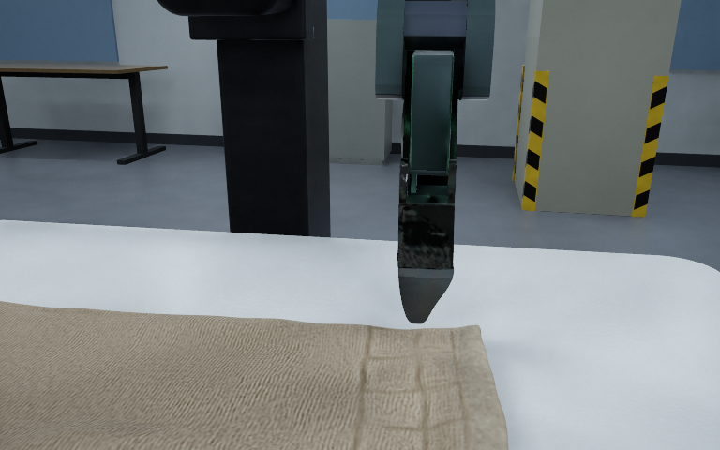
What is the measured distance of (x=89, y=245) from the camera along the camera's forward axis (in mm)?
541

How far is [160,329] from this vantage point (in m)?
0.36

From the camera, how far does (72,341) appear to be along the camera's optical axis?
1.142 feet

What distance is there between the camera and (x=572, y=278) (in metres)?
0.46

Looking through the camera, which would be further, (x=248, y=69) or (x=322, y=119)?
(x=322, y=119)

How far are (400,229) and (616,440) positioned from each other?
0.14 metres

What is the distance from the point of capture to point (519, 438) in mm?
276

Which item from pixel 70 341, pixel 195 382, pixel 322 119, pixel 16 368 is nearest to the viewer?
pixel 195 382

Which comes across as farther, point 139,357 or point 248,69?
point 248,69

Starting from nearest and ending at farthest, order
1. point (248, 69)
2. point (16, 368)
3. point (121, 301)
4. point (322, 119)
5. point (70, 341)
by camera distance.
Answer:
point (16, 368)
point (70, 341)
point (121, 301)
point (248, 69)
point (322, 119)

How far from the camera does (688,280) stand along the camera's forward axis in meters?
0.46

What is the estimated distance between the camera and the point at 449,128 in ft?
0.87

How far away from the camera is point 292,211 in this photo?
1.00m

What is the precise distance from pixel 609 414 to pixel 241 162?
0.80 metres

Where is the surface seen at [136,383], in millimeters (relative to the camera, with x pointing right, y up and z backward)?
(-117, -83, -300)

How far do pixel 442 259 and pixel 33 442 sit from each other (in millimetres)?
199

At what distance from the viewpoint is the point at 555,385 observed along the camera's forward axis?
0.32 metres

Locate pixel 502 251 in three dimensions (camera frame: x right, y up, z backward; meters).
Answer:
(0.130, -0.025, -0.525)

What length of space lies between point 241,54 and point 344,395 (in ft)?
2.51

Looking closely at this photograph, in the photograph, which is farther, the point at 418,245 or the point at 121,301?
the point at 121,301

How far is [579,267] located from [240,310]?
285 millimetres

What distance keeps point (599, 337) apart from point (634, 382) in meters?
0.05

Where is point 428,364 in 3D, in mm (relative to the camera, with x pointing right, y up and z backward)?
(37, -75, -310)
